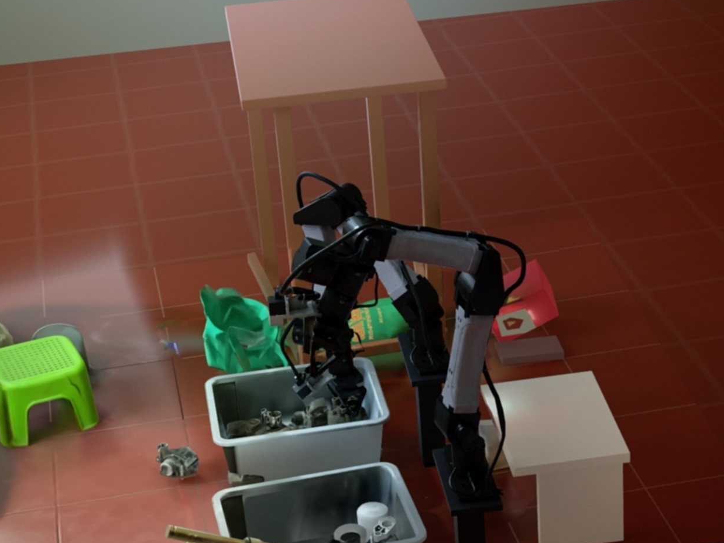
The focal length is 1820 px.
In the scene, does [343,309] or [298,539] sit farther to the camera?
[298,539]

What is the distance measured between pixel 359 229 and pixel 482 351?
0.380m

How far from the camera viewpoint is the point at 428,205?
13.469ft

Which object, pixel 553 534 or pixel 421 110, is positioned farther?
pixel 421 110

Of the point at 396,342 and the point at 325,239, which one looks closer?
the point at 325,239

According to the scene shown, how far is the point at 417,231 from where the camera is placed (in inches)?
123.71

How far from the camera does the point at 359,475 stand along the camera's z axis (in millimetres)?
3660

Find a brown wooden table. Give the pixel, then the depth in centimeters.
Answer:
(280,66), 410.0 centimeters

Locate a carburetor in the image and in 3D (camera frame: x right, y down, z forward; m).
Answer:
[173, 460], at (-0.404, 0.405, 3.893)

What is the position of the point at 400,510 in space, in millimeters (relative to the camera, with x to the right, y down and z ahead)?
(75, 471, 3576)

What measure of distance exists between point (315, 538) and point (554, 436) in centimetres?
53.2

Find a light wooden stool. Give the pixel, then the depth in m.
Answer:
(541,423), 3.612 m

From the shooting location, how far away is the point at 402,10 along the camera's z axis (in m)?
4.425

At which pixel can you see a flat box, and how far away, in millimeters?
(513,354), 4313 millimeters

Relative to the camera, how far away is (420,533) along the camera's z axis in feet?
11.242

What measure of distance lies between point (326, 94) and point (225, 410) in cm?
74.8

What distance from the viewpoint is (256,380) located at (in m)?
4.068

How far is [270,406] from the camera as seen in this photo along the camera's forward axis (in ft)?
13.420

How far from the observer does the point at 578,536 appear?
11.752 feet

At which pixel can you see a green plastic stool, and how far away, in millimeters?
(48, 371), 4116 millimeters

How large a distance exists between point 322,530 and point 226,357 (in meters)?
0.720

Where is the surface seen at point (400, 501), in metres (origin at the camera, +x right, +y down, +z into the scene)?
(0.076, 0.453, 3.569)
